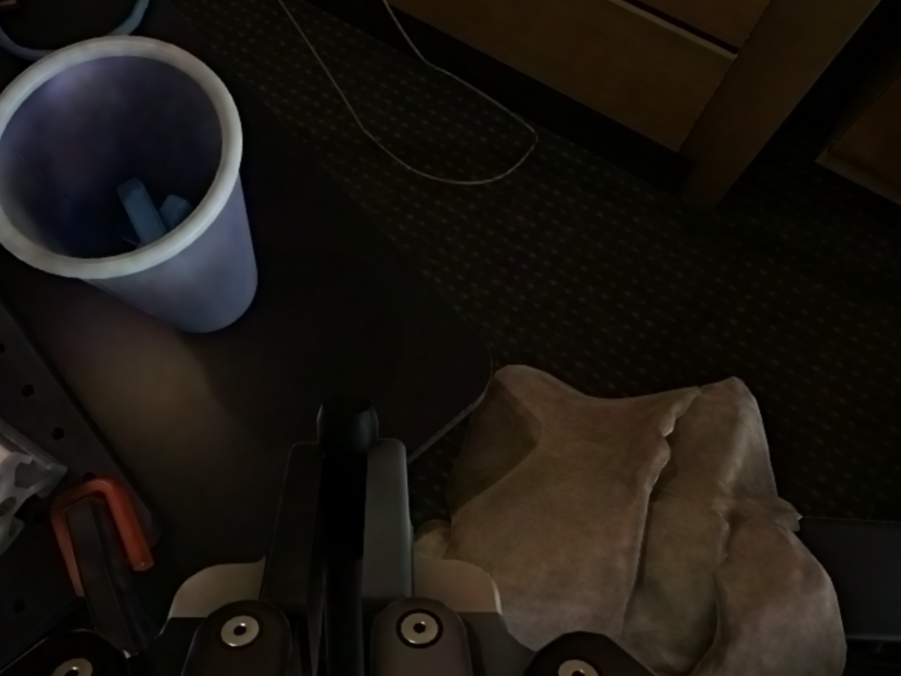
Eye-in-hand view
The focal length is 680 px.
Along the viewing direction, how far away is the cup near column 34, row 205 (inches)? Reply in plain English.
Around 9.5in.

The cup near column 34, row 205 sits on which side of the fingers, left or right? Reply in plain English.
Hmm, left.

Which way is the cable hank near column 141, row 6, left or right of the gripper jaws? Reply in plain English.
I'd say left.

How far forward is the cable hank near column 141, row 6, measured from the fingertips along where the gripper points (inches)? Reply in plain English.
12.5in or so.

